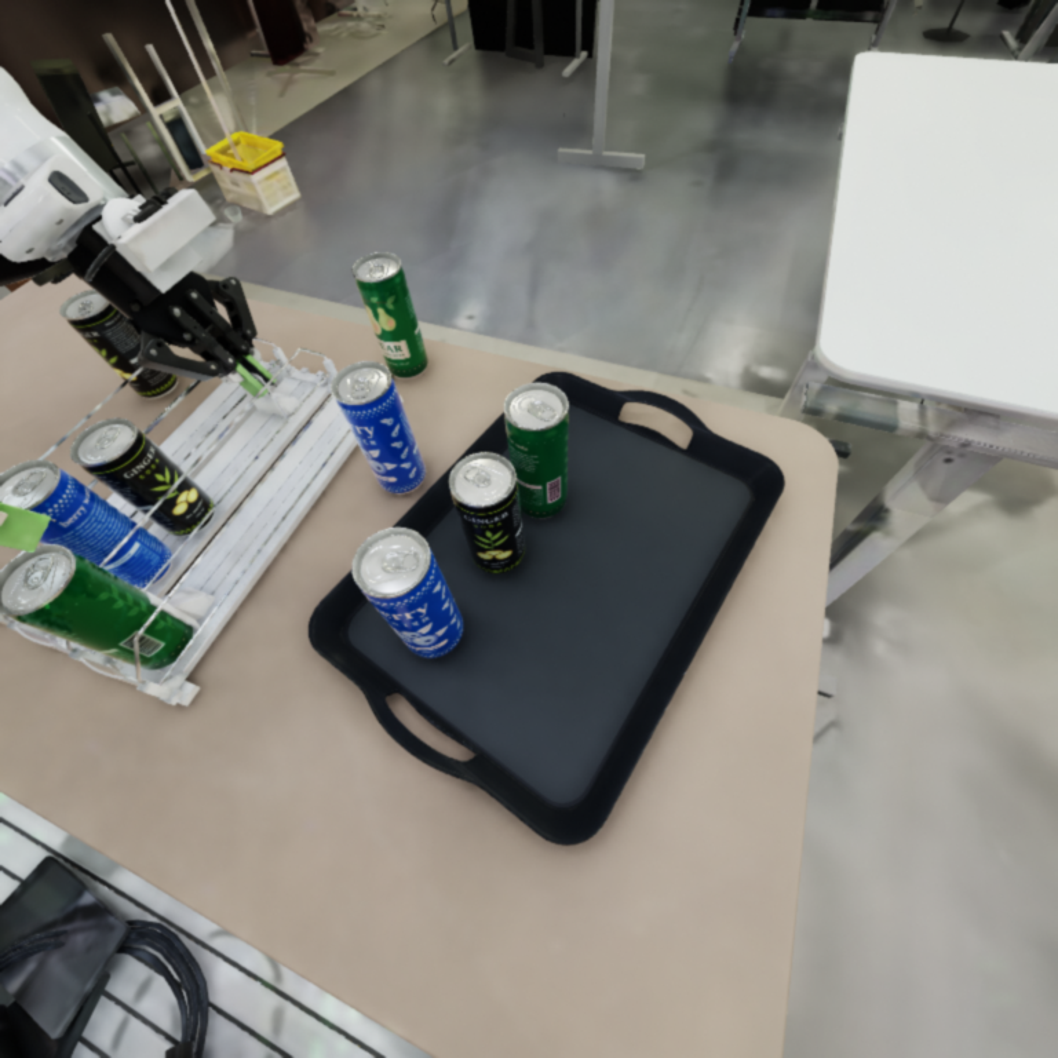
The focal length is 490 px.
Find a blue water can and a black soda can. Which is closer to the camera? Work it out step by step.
Blue water can: pixel (418, 606), depth ≈ 33.0 cm
Black soda can: pixel (130, 462), depth ≈ 40.7 cm
Compare the depths: 33.0 < 40.7
Closer: blue water can
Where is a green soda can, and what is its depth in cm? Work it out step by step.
Position in the image: (544, 462)
Edges: (509, 451), (567, 451)
Apparent span = 567 − 509 = 58 px
True span ≈ 4.9 cm
Depth = focal length × true span / apparent span = 490 × 4.9 / 58 = 41.4 cm
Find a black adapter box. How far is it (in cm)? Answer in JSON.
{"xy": [39, 981], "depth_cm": 41.6}
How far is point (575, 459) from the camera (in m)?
0.527
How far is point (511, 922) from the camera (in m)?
0.327
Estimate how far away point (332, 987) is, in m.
0.315
